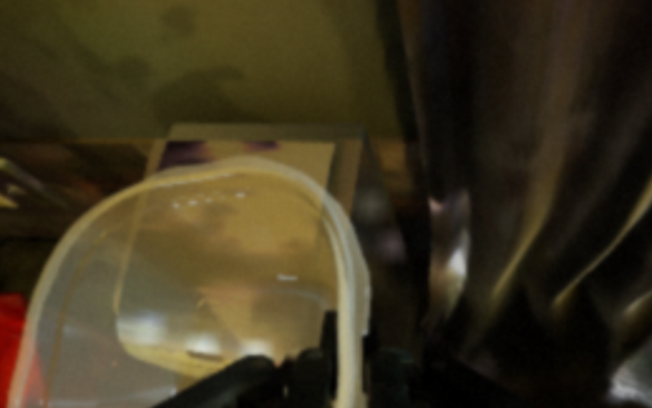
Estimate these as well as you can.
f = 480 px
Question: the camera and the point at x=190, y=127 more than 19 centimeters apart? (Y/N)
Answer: Y

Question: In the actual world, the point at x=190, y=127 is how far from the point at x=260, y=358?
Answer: 32.4 centimeters

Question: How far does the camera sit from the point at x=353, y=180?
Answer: 36.5 centimeters

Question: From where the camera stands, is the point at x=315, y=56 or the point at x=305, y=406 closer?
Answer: the point at x=305, y=406

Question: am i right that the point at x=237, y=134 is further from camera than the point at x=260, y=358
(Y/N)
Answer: Y

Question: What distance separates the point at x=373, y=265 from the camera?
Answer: 42.8 centimeters

